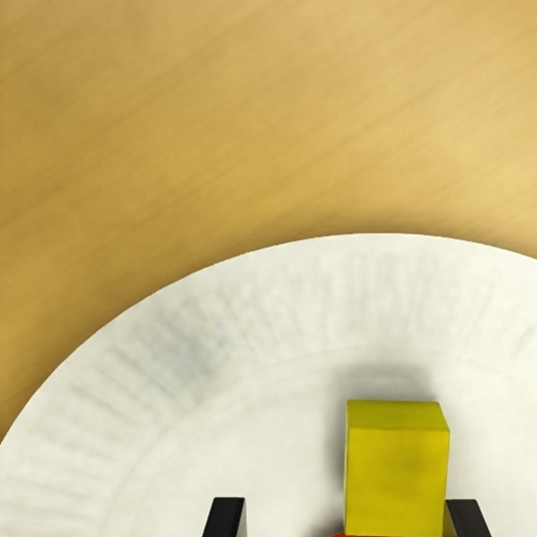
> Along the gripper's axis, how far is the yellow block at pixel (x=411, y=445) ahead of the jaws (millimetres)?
Still 21 mm.
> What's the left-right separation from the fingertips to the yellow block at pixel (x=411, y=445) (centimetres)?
Estimate: 1.8 cm to the right.
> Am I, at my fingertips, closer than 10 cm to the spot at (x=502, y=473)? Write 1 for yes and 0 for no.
1
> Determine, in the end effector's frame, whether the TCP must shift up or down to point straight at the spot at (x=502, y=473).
Shift down.
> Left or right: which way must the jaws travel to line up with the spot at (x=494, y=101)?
My answer: right.
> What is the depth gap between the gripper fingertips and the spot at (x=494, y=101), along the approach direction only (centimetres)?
4.2 cm along the approach axis.
